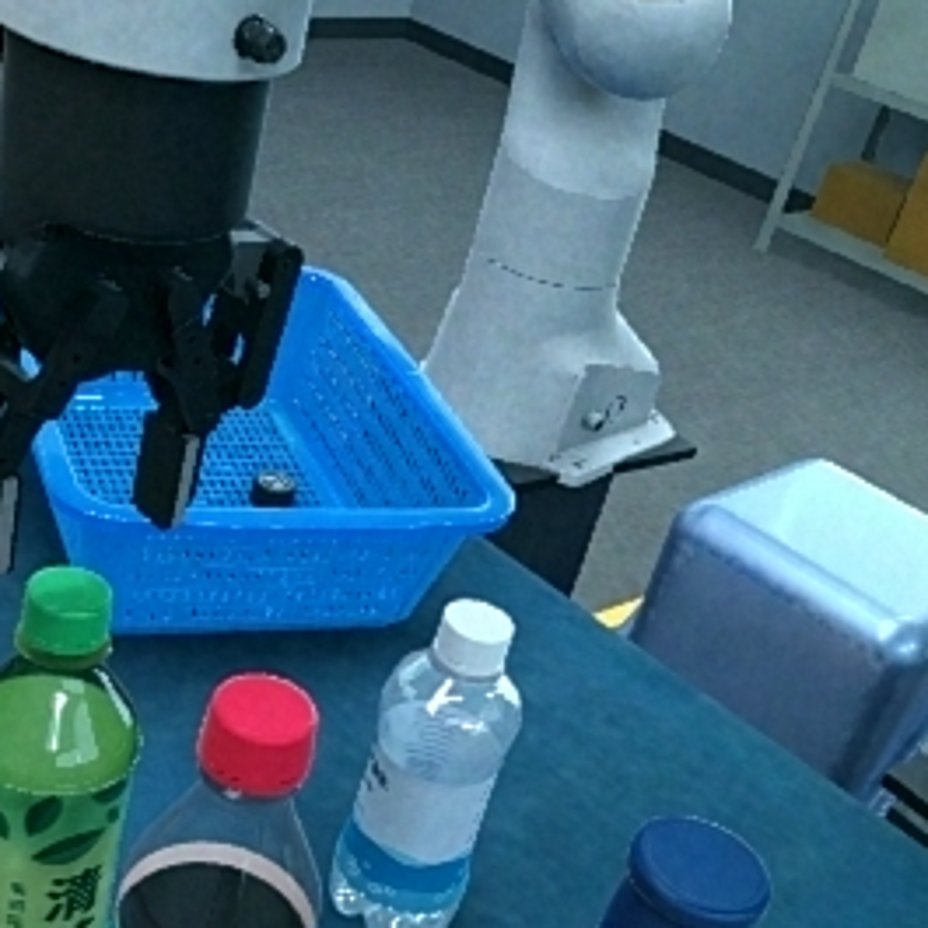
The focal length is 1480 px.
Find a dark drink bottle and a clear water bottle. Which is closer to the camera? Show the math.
Dark drink bottle: at (187, 905), depth ≈ 42.0 cm
Clear water bottle: at (418, 849), depth ≈ 64.2 cm
Comparison: 42.0 < 64.2
Closer to the camera: dark drink bottle
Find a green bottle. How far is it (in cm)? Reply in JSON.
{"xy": [54, 751], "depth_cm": 51.3}
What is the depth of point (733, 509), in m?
1.077
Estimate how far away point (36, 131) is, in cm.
39.7
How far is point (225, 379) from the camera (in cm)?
50.1
